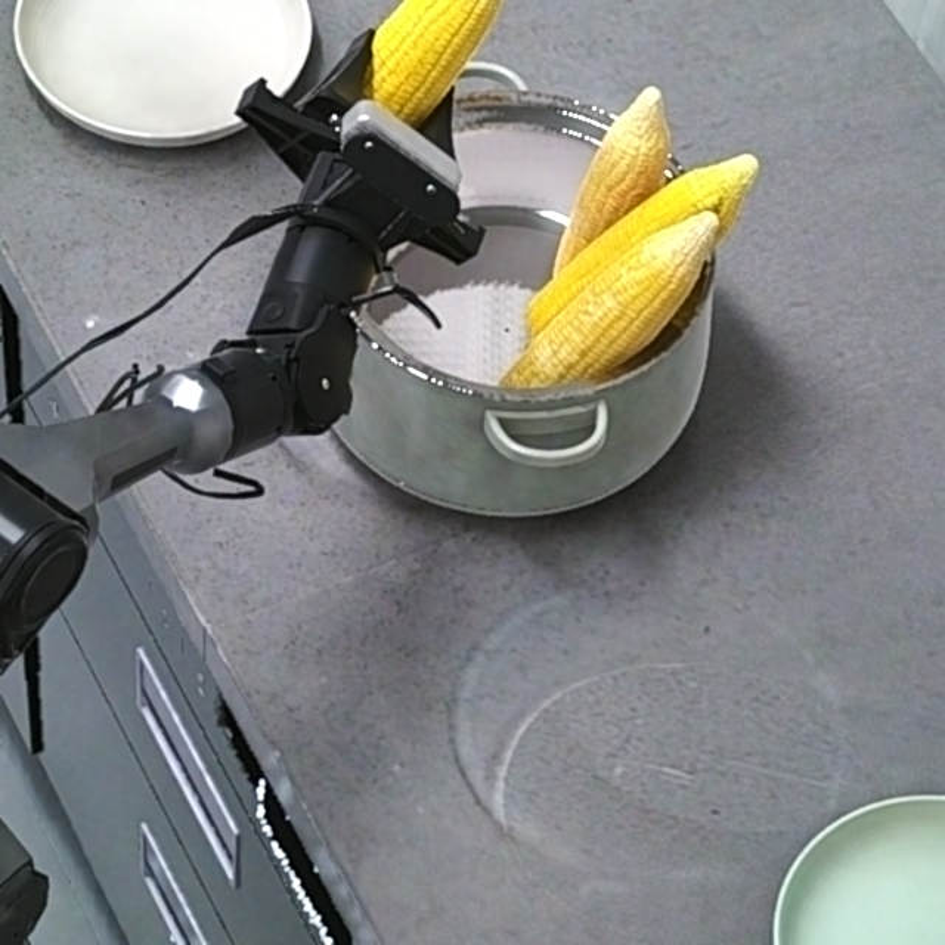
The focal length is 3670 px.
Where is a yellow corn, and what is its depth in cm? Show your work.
Location: (597, 338)
Endpoints: (591, 283), (647, 343)
Span in pixels = sqrt((647 - 591)^2 + (343 - 283)^2) = 82 px
Real span: about 4.9 cm
Distance = focal length * real span / span in pixels = 3670 * 4.9 / 82 = 219.3 cm
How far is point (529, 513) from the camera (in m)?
2.24
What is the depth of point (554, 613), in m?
2.23
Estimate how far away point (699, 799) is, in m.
2.16
